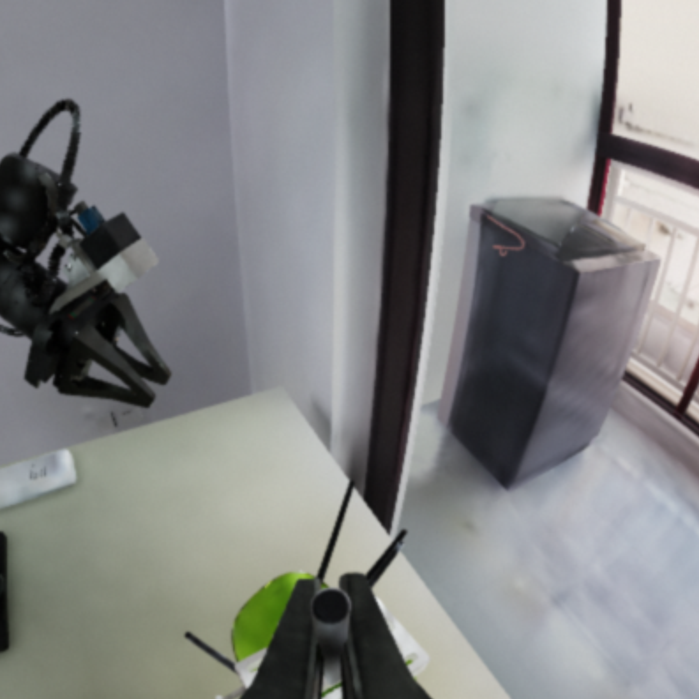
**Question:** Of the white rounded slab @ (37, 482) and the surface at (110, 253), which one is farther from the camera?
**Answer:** the white rounded slab @ (37, 482)

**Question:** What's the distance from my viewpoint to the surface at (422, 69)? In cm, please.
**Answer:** 60 centimetres

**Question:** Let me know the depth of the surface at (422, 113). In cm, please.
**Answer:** 63 centimetres

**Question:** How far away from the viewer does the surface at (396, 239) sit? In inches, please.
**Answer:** 31 inches

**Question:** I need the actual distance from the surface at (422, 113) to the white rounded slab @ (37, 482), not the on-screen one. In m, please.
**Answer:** 0.81 metres

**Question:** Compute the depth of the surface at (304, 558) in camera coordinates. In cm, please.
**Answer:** 57 centimetres

